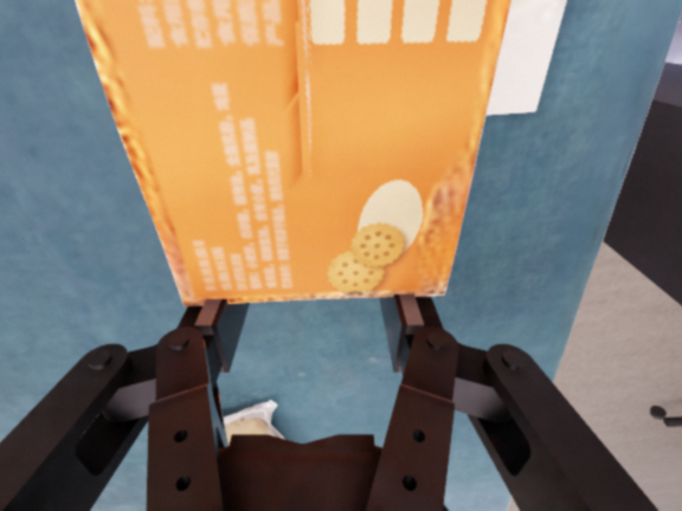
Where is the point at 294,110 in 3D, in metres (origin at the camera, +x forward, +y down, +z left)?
(0.078, -0.033, 0.011)

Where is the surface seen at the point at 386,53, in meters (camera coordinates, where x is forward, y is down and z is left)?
(0.073, -0.043, -0.009)

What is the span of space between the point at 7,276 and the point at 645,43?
0.370 metres

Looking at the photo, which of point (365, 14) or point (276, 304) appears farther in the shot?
point (276, 304)

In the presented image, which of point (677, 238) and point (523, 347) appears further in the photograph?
point (677, 238)

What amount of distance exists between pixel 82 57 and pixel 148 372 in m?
0.147

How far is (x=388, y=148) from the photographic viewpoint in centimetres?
8.4

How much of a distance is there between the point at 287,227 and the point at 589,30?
6.31 inches

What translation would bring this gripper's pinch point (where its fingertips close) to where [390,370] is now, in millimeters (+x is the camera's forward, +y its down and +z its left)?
(149, 84, -50)

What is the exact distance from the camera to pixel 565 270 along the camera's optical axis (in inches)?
8.94

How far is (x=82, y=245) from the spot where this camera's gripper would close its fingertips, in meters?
0.164

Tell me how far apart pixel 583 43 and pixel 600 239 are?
11.5 centimetres

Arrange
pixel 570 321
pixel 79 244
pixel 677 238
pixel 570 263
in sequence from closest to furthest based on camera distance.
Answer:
pixel 79 244 < pixel 570 263 < pixel 570 321 < pixel 677 238

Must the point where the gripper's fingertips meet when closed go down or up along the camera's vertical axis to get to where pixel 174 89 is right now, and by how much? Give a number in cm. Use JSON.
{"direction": "up", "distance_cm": 4.6}

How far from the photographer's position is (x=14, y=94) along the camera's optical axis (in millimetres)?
154

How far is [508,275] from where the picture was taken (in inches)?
8.97

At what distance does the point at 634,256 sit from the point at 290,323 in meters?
0.337

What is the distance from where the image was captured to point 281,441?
7.3cm

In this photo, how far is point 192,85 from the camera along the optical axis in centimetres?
7.3

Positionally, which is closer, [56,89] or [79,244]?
[56,89]

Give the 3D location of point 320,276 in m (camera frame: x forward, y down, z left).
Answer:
(0.105, 0.006, 0.007)

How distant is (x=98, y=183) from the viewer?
0.181 meters

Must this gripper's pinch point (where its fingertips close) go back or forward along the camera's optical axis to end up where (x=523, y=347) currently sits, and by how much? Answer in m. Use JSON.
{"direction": "forward", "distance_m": 0.137}

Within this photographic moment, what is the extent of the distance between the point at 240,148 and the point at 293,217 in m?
0.022

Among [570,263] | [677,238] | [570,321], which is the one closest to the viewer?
[570,263]

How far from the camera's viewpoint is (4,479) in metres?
0.063

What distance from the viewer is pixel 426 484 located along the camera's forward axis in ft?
0.201
